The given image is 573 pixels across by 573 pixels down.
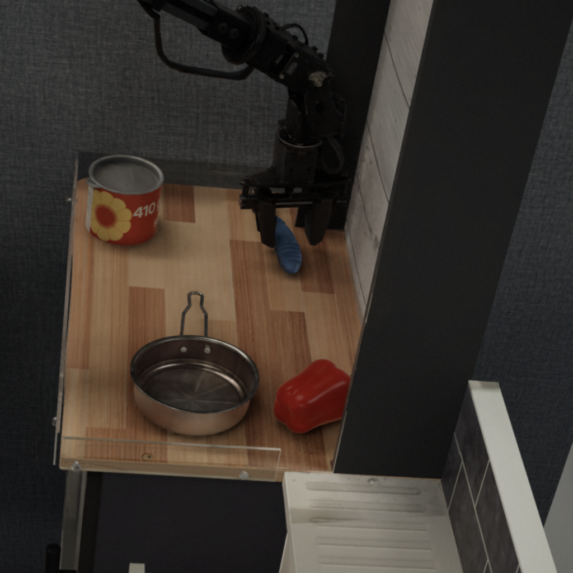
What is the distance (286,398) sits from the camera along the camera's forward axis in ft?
3.698

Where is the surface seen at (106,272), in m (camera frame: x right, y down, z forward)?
(-0.156, -0.012, 1.283)

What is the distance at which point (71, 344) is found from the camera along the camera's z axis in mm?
1193

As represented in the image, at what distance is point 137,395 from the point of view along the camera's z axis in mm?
1128

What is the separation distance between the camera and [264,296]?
1288mm

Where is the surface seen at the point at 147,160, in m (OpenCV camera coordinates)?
(-0.126, -0.114, 1.338)

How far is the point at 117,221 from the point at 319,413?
0.292 metres

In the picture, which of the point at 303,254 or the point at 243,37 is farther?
the point at 303,254

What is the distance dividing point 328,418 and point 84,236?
31.7 cm

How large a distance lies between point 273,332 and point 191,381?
10.4 cm

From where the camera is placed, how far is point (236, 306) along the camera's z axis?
126.9 cm

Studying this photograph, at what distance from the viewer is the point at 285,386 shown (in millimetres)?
1131

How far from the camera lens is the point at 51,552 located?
1175mm

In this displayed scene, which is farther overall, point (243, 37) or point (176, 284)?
point (176, 284)

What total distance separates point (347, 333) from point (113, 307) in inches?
7.85

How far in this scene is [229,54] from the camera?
119.4 cm

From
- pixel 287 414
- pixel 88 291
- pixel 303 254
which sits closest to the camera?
pixel 287 414
